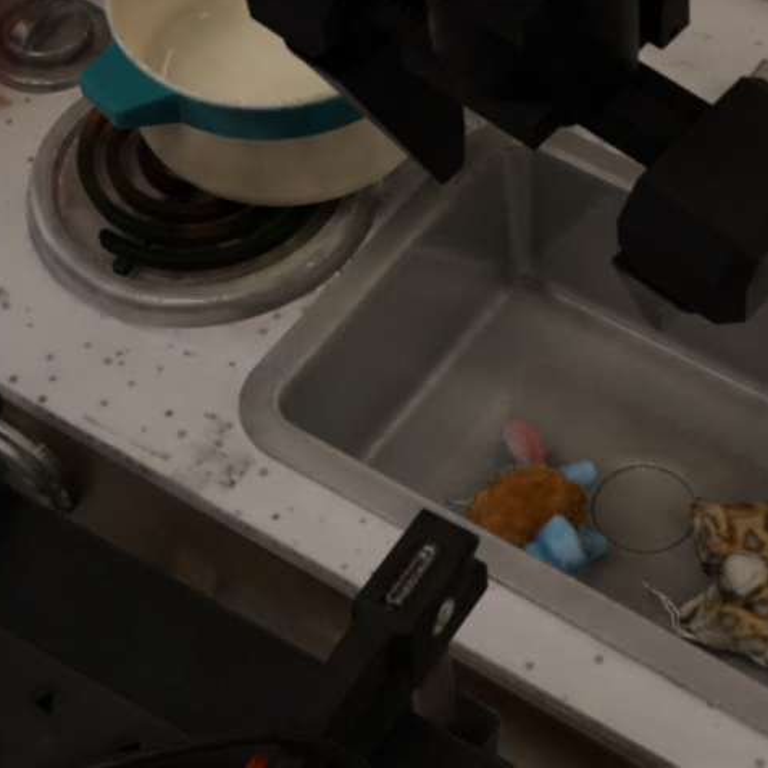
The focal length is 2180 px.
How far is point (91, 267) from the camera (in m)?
0.801
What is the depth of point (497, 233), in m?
0.866
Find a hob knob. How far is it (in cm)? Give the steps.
Location: (31, 39)
Edge pixels: (4, 46), (90, 18)
Size in the image = √((90 − 4)² + (46 − 18)²) = 90 px
Real size ≈ 3.6 cm
Distance from the camera = focal length × real size / size in the image = 2180 × 3.6 / 90 = 87.2 cm
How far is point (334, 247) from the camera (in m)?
0.807
